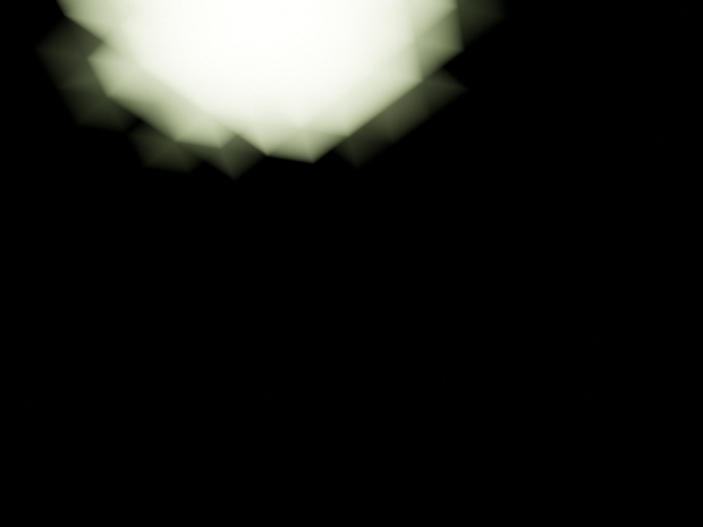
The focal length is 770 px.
> Depth of the point at (464, 59) from the viewer?
a: 44.6 cm b: 4.9 cm c: 10.3 cm d: 21.4 cm
a
> So how far away from us is the point at (151, 292) in this picture?
a: 56.1 cm b: 90.3 cm c: 145.3 cm
a
> what is distance of the point at (607, 283) to the camera
a: 34.5 cm b: 58.1 cm c: 97.9 cm d: 20.5 cm
b
> Camera-to-point at (166, 343) range?
a: 60.0 cm b: 117.7 cm
a
> How far away from the viewer does the point at (677, 370) sit?
a: 65.8 cm b: 314.0 cm c: 143.7 cm
a
> Which sits closer to the camera, the point at (358, 81) or the point at (404, 367), in this frame?
a: the point at (358, 81) b: the point at (404, 367)
a
> distance the point at (677, 370) and the point at (358, 81)
a: 20.1 cm b: 39.2 cm
b
> So how far is the point at (166, 343) from the point at (464, 59)?
a: 80.3 cm b: 31.6 cm c: 50.4 cm
b
